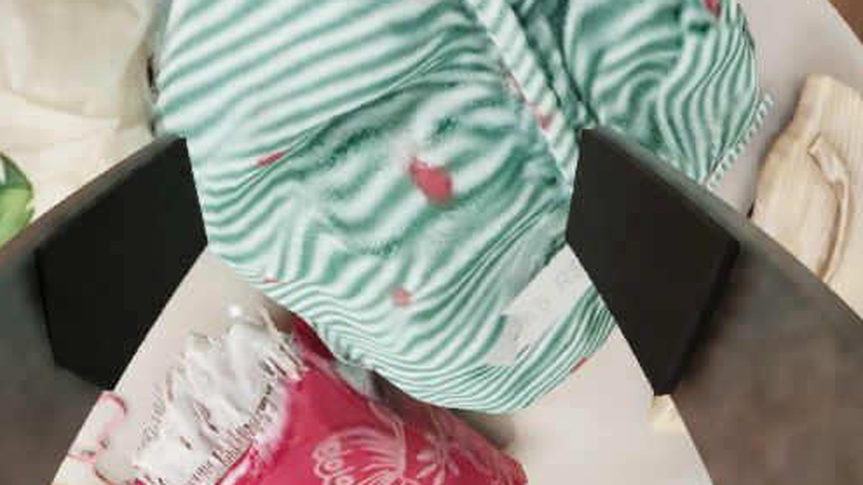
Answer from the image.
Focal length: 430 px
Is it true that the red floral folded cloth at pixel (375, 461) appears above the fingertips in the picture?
No.

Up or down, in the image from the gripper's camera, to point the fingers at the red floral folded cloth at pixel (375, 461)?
Down.

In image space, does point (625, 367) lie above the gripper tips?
No.

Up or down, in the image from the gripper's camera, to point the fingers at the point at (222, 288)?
Down.

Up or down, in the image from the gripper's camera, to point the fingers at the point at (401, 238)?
Down.

